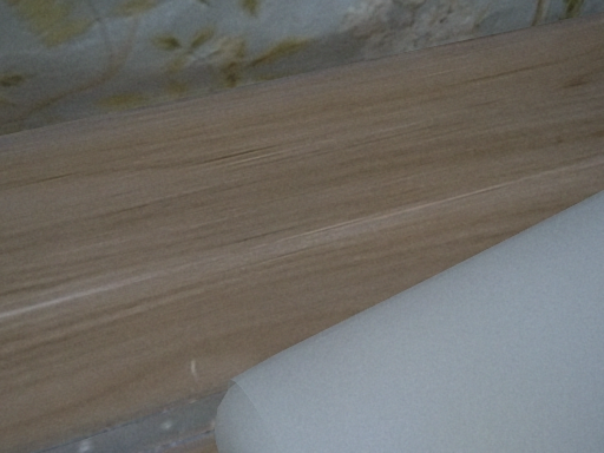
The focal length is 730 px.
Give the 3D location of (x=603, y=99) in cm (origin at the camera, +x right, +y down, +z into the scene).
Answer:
(22.0, -9.3, 53.1)

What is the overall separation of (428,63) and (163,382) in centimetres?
34.0

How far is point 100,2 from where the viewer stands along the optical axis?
1.441ft

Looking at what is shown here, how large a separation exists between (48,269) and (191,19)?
188mm

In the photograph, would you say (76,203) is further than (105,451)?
Yes

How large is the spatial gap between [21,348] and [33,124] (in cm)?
19.9

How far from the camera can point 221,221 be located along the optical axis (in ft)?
1.447

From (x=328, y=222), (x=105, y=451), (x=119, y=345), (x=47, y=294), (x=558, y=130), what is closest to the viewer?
(x=105, y=451)

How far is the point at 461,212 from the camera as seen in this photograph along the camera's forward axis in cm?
44.4

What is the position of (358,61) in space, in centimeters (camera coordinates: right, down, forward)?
(4.4, -13.0, 57.5)

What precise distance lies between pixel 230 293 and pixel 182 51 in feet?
0.625

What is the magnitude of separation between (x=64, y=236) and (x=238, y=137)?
0.138 metres

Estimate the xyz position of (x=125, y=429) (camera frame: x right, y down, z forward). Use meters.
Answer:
(-0.082, 0.095, 0.339)

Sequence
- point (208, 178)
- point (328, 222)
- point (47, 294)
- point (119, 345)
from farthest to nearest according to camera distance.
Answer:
point (208, 178) > point (328, 222) > point (47, 294) > point (119, 345)

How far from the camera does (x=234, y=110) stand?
1.725ft

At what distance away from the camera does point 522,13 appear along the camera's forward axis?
0.603 m

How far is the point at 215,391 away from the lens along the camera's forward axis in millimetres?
354

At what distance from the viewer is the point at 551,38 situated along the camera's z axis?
59.5cm

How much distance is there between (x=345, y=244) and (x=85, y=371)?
0.160m

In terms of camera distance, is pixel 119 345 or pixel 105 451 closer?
pixel 105 451

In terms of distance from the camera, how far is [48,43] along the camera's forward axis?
450 millimetres

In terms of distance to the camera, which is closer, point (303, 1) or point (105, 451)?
point (105, 451)

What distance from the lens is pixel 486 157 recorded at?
483 mm
